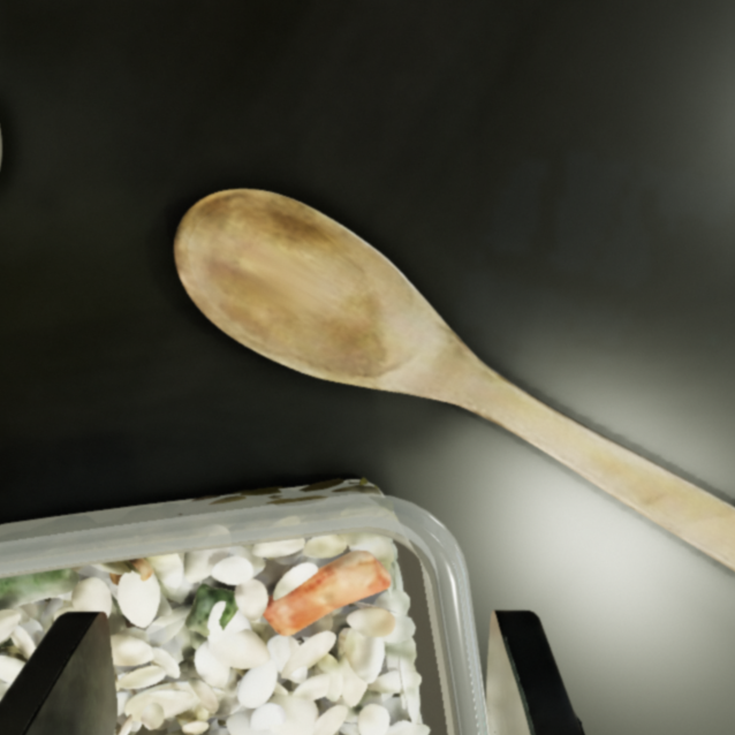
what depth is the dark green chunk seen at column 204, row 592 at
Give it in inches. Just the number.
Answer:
8.1
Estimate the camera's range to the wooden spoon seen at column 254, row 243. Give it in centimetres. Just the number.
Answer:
20.2
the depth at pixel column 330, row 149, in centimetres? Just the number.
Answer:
20.4
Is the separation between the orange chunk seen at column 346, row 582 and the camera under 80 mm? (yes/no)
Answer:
no
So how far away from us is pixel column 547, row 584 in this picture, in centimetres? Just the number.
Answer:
24.2
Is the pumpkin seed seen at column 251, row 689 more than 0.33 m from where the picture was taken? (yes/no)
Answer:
no
